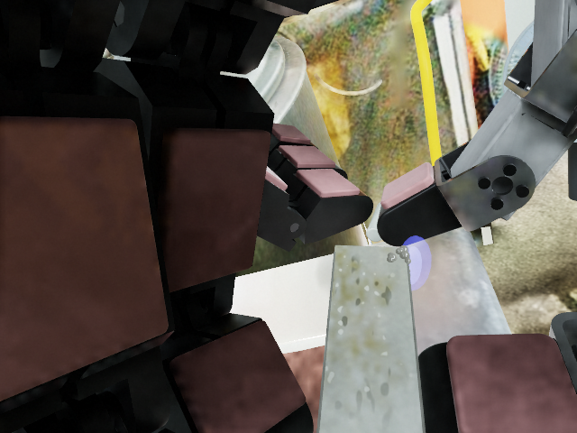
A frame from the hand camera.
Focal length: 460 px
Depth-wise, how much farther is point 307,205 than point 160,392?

12 cm

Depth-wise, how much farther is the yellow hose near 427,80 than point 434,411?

63 cm

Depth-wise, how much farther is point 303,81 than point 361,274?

36 cm

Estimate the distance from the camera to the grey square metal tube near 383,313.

11 cm

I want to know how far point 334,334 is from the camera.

11 cm

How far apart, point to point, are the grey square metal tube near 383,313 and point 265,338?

3 cm

